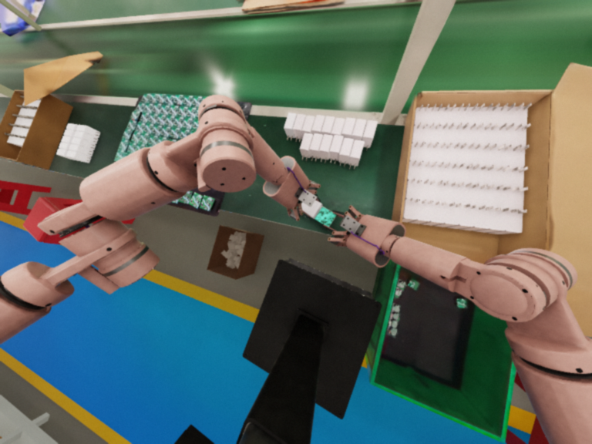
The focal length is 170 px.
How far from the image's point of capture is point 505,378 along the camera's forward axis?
2.269 feet

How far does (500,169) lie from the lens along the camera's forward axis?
0.380 metres

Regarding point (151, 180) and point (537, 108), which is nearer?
point (151, 180)

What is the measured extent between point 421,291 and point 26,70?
86.34 inches

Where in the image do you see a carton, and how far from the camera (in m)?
(35,129), 0.766 m

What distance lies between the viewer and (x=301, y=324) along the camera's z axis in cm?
80.0

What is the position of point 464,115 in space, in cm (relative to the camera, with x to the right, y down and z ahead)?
(40.9, -25.9, 42.0)

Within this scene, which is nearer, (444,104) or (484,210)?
(484,210)

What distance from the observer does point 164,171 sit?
0.190 metres

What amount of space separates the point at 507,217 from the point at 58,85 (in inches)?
66.49

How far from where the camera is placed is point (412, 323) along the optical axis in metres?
0.992

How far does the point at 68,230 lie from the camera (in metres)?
0.234

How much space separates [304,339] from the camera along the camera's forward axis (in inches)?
27.26

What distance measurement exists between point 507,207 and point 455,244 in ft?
0.395

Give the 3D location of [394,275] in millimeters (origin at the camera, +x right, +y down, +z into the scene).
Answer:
(468, 255, 824)

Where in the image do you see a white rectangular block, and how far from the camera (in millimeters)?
(516, 134), 392 millimeters

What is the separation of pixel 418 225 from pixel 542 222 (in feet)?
0.648

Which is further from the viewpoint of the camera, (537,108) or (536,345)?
(537,108)

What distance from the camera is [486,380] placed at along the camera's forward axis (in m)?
0.754
